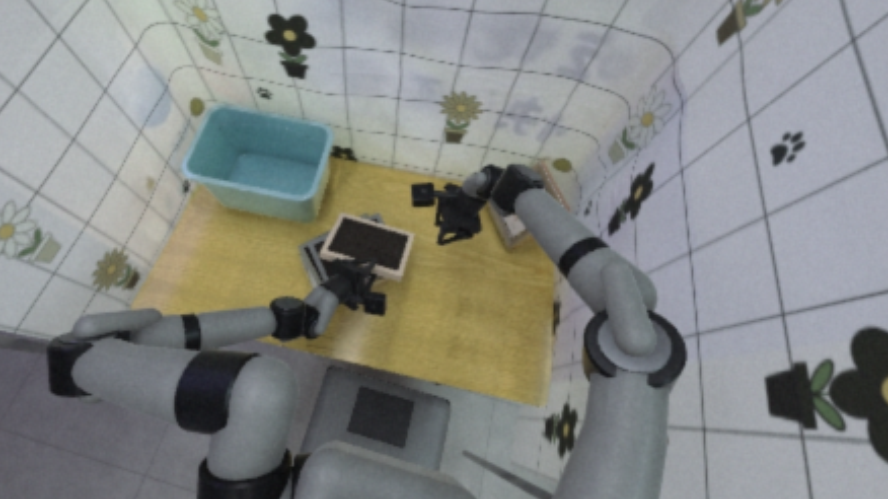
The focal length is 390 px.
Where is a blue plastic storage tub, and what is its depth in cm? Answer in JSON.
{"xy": [276, 149], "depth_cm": 106.7}
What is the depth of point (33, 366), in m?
1.563
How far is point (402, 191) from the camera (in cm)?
109.1
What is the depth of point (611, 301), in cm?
40.5
